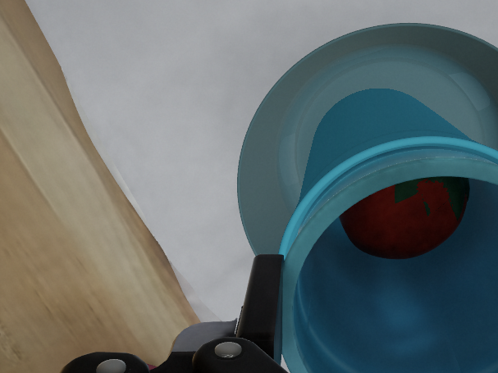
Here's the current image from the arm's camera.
Q1. Distance from the jaw tips to the blue cup at (360, 120) along the approach axis?
A1. The forward offset of the blue cup at (360, 120) from the gripper's fingertips along the tool axis is 5.2 cm.

Q2. Is the target, the point at (226, 125), left or right of where the fingers are?
A2. In this image, the point at (226, 125) sits on the gripper's left.

Q3. Across and up/down, how far is the blue cup at (360, 120) from where the TCP is pointing?
A3. The lateral and vertical move bringing the gripper in line with the blue cup at (360, 120) is 1.7 cm left and 2.9 cm up.

